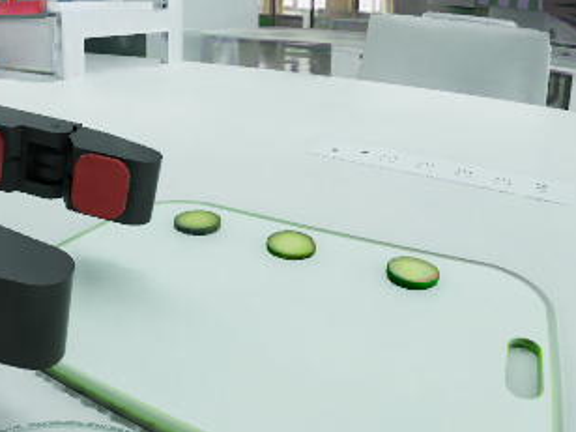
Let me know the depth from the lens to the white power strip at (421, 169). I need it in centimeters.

About 53 cm from the camera.

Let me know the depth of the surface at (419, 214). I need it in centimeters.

About 42 cm from the camera.

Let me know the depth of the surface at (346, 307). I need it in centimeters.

About 27 cm from the camera.

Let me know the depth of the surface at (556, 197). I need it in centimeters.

About 47 cm from the camera.

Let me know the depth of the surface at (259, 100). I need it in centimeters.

About 83 cm from the camera.

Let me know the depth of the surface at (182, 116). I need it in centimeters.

About 69 cm from the camera.

